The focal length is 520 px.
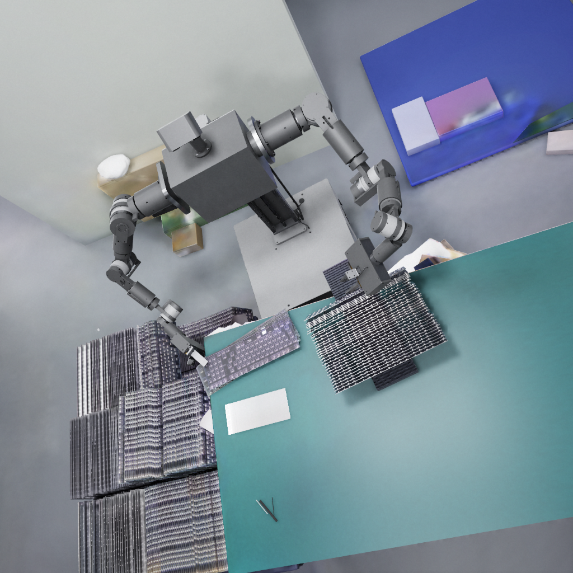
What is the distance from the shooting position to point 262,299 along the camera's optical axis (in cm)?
247.7

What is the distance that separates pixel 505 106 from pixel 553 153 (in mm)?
364

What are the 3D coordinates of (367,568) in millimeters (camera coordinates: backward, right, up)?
(-2197, 342, -1194)

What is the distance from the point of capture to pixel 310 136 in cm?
294.7

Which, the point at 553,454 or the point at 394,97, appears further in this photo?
the point at 394,97

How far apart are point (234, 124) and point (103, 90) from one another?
42.69 inches

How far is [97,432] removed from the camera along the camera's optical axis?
7.990 ft

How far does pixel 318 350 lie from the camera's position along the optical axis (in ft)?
5.448

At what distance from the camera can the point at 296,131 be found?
167.8 centimetres

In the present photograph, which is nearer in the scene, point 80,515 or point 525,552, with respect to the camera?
point 525,552

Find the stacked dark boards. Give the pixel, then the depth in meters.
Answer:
[146, 423], 2.207 meters

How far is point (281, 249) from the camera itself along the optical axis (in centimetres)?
253.6

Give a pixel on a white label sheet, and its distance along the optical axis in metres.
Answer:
(249, 417), 1.803 metres

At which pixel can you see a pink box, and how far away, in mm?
(459,113), 2693 mm

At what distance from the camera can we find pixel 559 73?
2627 millimetres

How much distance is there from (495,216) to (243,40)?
1441 millimetres

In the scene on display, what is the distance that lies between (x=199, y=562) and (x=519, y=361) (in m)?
1.424

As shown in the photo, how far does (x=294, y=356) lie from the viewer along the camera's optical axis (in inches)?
71.82

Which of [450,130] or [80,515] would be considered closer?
[80,515]

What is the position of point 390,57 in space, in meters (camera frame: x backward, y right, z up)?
(-3.059, 0.614, 1.349)
